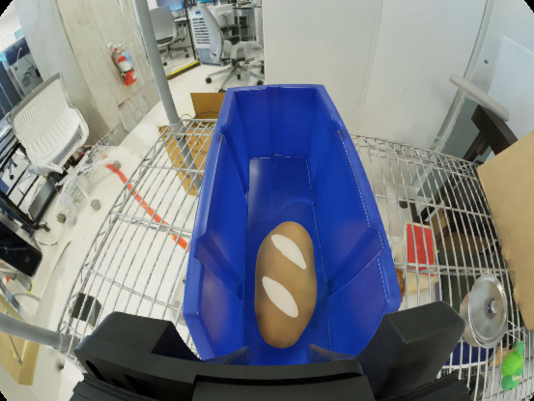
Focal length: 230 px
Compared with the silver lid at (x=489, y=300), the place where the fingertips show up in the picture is lower.
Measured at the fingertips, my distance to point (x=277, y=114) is 29 cm.
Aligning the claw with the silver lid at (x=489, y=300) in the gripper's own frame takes 29 cm to the right and 4 cm down.
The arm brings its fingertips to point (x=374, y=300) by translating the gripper 6 cm to the right, 3 cm up and 1 cm forward.
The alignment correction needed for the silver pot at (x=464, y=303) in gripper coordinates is 26 cm to the right and 5 cm down.
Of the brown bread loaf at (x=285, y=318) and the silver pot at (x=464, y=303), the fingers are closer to the brown bread loaf.
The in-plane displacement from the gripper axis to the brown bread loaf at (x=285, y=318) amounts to 1 cm to the right and 2 cm down.
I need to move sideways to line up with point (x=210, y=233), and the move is 5 cm to the left.
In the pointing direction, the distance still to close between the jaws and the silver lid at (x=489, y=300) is 4 cm.
